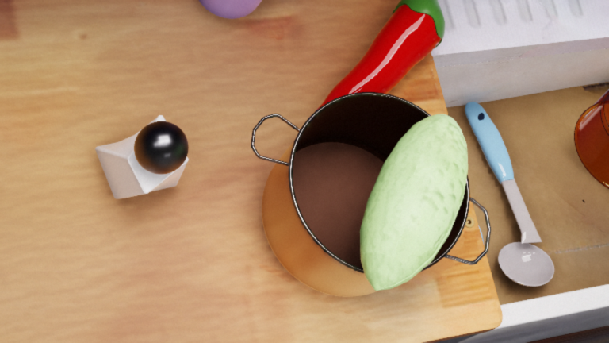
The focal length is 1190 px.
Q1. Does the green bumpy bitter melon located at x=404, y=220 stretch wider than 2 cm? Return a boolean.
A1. True

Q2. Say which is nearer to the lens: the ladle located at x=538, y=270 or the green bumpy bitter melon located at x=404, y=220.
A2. The green bumpy bitter melon.

